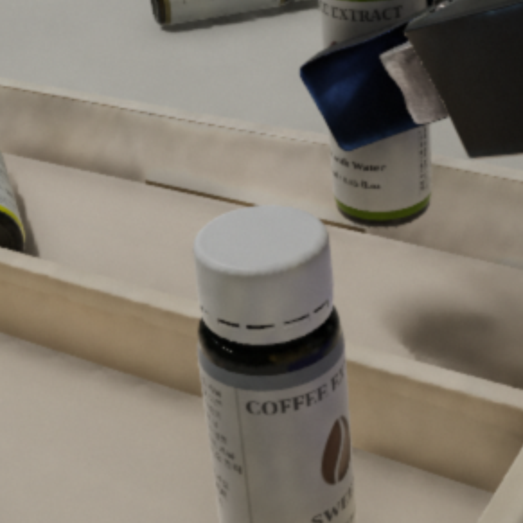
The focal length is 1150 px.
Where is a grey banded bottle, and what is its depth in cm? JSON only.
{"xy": [270, 437], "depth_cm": 17.8}
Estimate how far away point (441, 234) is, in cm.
31.8
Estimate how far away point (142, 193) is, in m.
0.369
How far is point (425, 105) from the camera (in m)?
0.221
